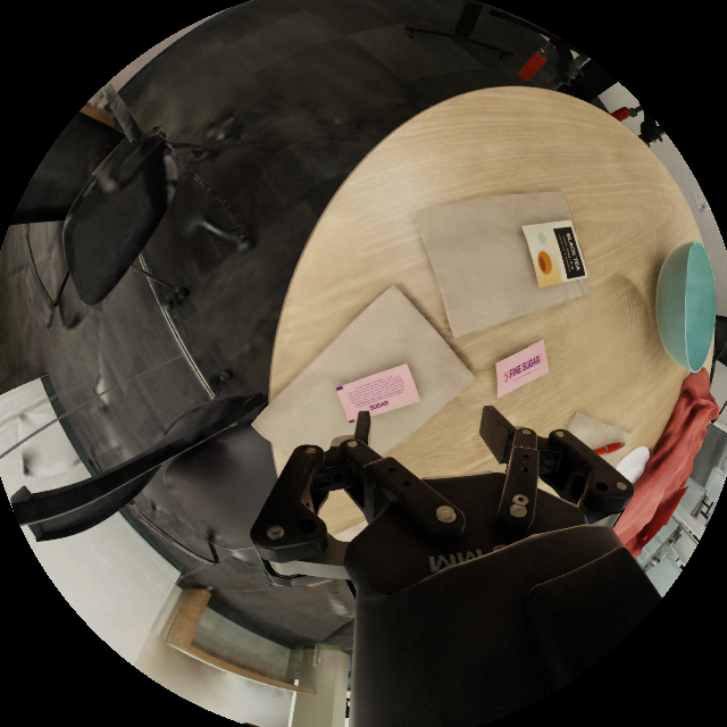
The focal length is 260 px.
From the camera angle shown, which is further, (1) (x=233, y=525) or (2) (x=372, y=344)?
(1) (x=233, y=525)

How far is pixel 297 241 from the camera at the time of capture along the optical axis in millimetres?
845

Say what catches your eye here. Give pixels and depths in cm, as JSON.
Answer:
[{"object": "chair", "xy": [230, 486], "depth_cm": 53.9}, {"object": "beige paper", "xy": [485, 248], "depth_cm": 18.3}, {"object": "small tea bag", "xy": [557, 249], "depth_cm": 17.4}, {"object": "pink paper sugar packet", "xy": [400, 389], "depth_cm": 20.8}]

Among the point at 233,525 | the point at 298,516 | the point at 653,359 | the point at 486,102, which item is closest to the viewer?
the point at 298,516

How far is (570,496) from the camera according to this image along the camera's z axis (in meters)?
0.083

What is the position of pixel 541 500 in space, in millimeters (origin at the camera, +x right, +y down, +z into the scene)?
(62, 48, 68)

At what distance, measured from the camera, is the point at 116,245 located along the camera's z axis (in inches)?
15.98

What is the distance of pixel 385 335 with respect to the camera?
20.0 centimetres

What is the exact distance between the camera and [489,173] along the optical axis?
167 mm

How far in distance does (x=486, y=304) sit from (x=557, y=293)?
78mm

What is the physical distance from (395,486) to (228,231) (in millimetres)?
1070

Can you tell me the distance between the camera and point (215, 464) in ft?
1.699

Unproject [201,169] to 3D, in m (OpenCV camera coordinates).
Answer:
(-0.690, -0.825, 0.748)

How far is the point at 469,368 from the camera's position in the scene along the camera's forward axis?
8.32 inches

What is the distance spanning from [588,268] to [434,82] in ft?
3.994

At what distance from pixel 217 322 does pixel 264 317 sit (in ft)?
0.686

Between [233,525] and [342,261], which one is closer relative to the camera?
[342,261]

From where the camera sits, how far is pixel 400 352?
0.204 m
